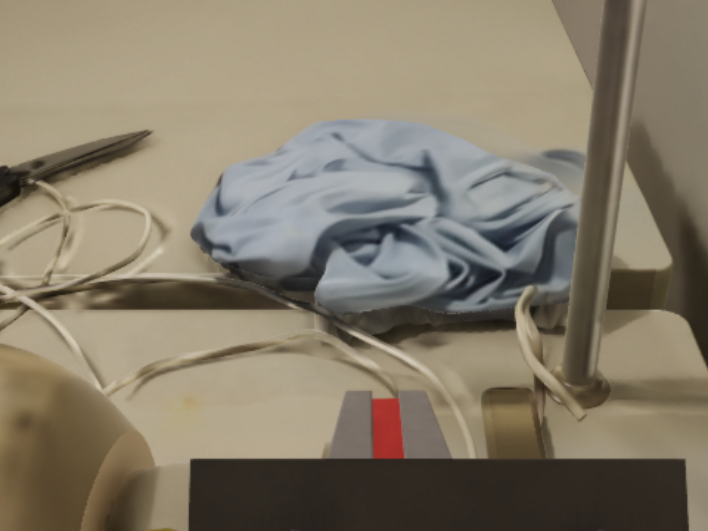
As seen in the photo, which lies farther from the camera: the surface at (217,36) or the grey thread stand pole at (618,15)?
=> the surface at (217,36)
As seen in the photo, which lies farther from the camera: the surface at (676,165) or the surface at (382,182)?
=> the surface at (676,165)
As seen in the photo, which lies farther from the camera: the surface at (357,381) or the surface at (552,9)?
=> the surface at (552,9)
